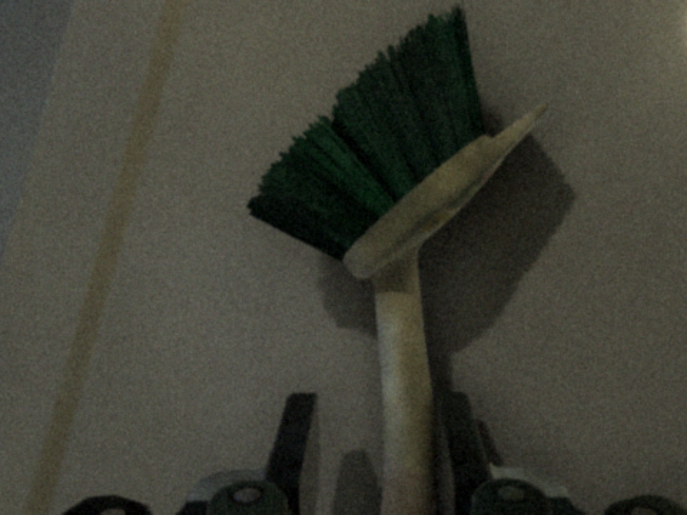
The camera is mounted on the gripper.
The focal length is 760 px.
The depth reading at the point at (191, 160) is twenty-two centimetres.
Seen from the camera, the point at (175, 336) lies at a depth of twenty-one centimetres.
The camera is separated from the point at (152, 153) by twenty-three centimetres.
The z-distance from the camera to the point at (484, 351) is seventeen centimetres.
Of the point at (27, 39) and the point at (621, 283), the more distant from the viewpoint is the point at (27, 39).
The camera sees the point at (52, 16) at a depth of forty centimetres.
